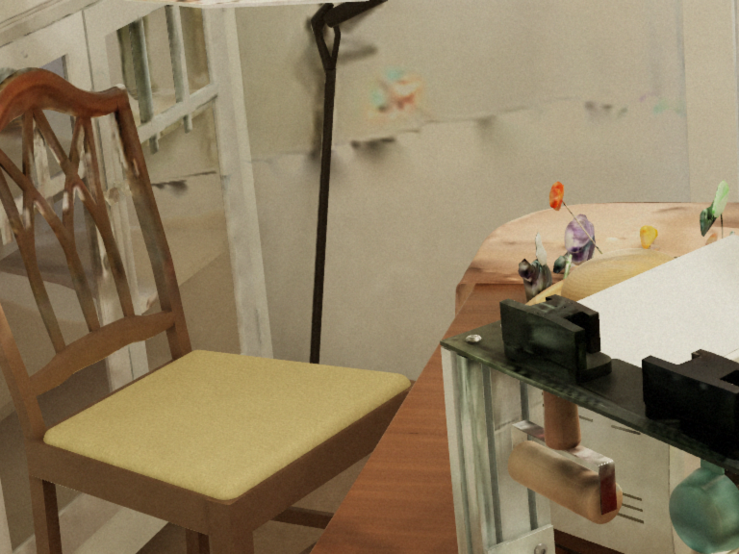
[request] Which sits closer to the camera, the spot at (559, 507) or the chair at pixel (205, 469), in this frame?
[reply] the spot at (559, 507)
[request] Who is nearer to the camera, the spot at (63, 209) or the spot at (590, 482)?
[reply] the spot at (590, 482)
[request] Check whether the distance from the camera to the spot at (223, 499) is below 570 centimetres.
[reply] yep
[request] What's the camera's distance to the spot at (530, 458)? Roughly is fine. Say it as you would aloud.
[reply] one hundred eighty-four centimetres
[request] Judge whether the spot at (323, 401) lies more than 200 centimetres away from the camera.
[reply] yep
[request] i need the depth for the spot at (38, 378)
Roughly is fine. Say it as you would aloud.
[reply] three hundred thirty-one centimetres
